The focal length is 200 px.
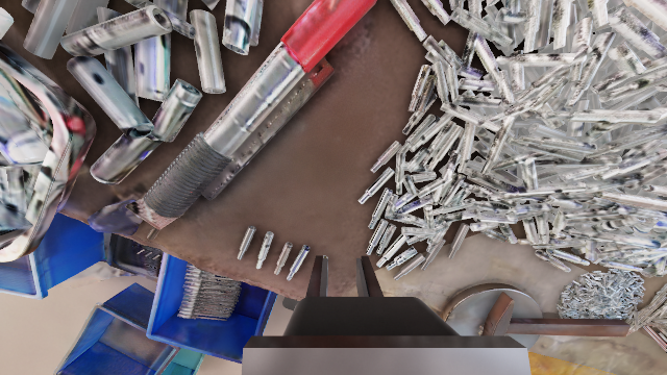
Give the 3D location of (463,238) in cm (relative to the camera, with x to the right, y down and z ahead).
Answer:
(14.8, 5.8, 22.6)

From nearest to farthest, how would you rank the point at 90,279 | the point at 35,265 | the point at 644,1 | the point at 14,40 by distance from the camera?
the point at 644,1 → the point at 14,40 → the point at 35,265 → the point at 90,279

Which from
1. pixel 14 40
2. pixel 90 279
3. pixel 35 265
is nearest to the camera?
pixel 14 40

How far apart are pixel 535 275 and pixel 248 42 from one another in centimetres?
40.5

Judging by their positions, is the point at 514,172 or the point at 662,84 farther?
the point at 514,172

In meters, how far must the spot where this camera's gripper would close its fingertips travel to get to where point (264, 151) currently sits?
0.152

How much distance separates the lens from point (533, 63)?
6.35 inches

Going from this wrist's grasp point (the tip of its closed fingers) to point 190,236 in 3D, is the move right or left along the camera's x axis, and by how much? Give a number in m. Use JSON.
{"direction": "left", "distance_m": 0.178}

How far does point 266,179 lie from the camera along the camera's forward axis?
0.221m

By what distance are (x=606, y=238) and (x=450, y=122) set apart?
19.0 cm

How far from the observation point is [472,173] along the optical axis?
19.6 cm

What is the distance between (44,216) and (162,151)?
0.354 ft

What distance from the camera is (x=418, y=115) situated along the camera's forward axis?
194mm

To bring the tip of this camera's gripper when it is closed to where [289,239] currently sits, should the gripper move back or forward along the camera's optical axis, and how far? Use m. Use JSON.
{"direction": "forward", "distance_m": 0.123}

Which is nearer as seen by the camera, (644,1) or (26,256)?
(644,1)

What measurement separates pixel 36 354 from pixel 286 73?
6.451 feet

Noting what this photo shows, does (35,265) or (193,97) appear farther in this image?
(35,265)

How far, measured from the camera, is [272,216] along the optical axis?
0.759 feet

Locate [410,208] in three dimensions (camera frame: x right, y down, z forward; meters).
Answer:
(0.084, 0.023, 0.217)

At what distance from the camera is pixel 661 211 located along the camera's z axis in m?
0.169

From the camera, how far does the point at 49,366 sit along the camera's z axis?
1041mm

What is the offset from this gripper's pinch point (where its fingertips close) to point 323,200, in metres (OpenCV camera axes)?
(-0.016, -0.032, 0.111)

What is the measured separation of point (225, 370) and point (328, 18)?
4.972ft

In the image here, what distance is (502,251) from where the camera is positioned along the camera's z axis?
0.241 m

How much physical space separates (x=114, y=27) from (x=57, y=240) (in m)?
0.600

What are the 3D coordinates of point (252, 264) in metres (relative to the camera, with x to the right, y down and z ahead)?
(-0.101, 0.096, 0.247)

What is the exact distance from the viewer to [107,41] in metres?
0.157
